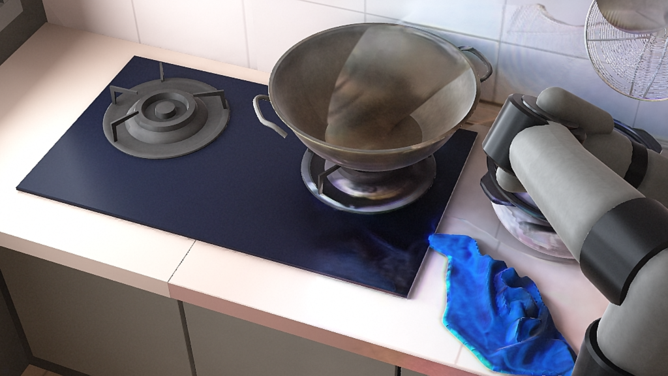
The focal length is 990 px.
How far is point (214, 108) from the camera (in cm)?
187.3
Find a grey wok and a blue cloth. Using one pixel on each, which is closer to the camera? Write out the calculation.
Grey wok: pixel (395, 68), depth ~ 177.8 cm
Blue cloth: pixel (511, 308), depth ~ 150.0 cm
Depths: 150.0 < 177.8
Answer: blue cloth
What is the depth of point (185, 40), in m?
2.007
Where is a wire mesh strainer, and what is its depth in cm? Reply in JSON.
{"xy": [608, 39], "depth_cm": 148.7}
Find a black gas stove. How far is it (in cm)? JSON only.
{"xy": [214, 192], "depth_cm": 170.8}
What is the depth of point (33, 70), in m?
1.991
